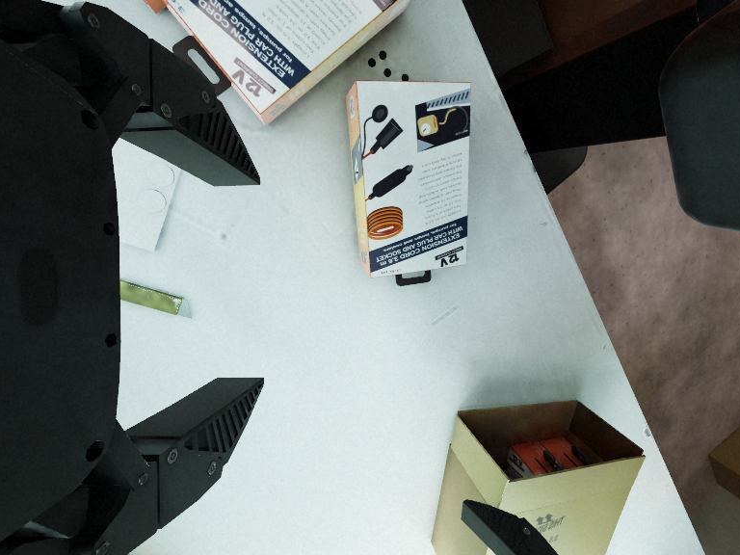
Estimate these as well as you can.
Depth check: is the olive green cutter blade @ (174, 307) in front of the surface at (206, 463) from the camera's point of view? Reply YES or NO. NO.
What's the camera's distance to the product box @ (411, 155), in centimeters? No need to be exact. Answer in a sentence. The depth at the product box @ (411, 155) is 27 centimeters.
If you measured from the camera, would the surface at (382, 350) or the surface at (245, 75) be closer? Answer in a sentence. Between the surface at (245, 75) and the surface at (382, 350), the nearer to the camera turns out to be the surface at (245, 75).
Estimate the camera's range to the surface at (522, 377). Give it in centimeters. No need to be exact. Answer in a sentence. The estimated depth of the surface at (522, 377) from the camera is 44 centimeters.
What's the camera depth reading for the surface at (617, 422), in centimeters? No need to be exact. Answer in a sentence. The camera sees the surface at (617, 422) at a depth of 52 centimeters.
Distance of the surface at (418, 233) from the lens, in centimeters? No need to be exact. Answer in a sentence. The distance between the lens and the surface at (418, 233) is 29 centimeters.
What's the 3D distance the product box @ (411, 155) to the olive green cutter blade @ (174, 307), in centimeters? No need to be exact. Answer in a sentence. From the product box @ (411, 155) to the olive green cutter blade @ (174, 307) it is 26 centimeters.
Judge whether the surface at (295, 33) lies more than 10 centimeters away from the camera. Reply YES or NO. YES.
